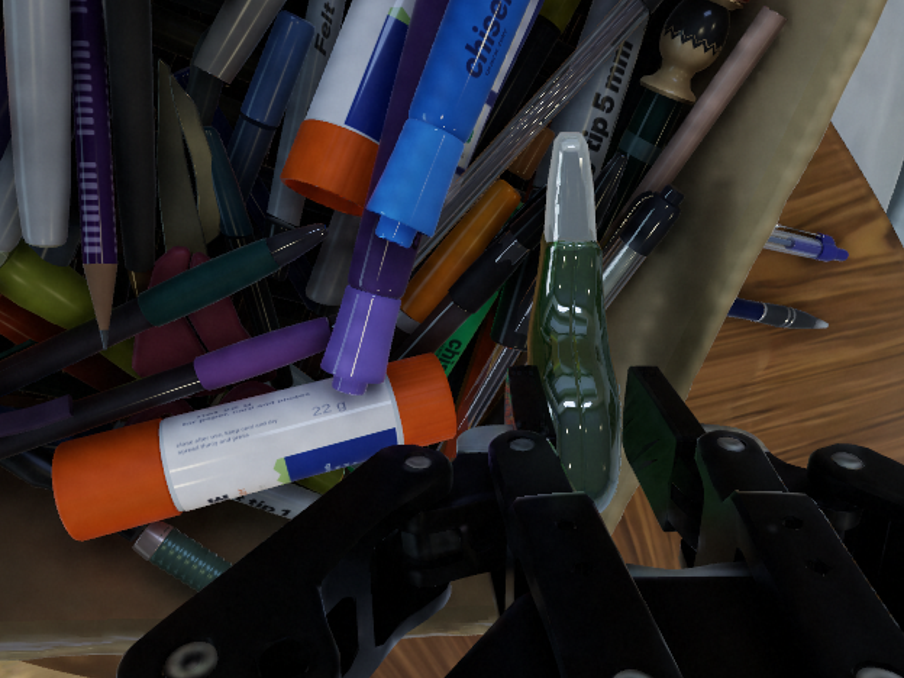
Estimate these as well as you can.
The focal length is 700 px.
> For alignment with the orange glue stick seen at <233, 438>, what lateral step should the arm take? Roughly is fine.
Maybe 3 in left.
